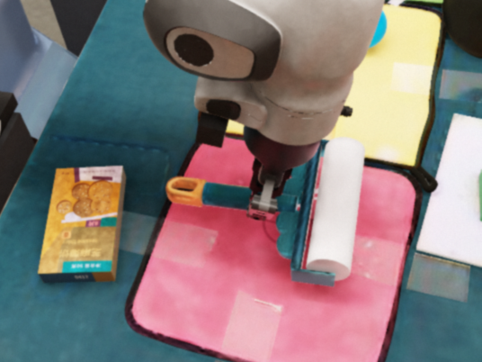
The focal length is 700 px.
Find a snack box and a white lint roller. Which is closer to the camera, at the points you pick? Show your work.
Snack box: pixel (76, 247), depth ≈ 80.5 cm
White lint roller: pixel (337, 247), depth ≈ 70.0 cm
Comparison: 70.0 < 80.5
Closer: white lint roller
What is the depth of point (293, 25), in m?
0.505
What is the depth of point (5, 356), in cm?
76.4
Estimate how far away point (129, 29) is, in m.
1.047
